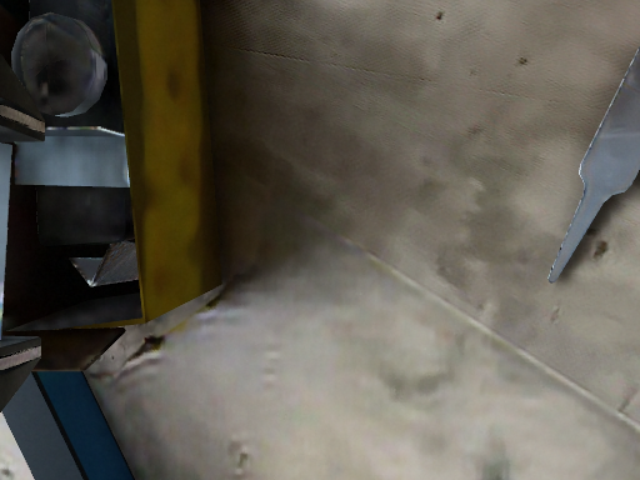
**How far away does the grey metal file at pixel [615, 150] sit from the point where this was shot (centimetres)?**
From where the picture was taken, the grey metal file at pixel [615, 150] is about 20.0 centimetres away.

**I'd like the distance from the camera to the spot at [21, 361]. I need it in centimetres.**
The spot at [21, 361] lies at roughly 14.7 centimetres from the camera.

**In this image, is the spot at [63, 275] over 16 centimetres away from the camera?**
Yes.

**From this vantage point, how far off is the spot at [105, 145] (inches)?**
In camera coordinates, the spot at [105, 145] has a depth of 8.5 inches.

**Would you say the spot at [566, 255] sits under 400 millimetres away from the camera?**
Yes.

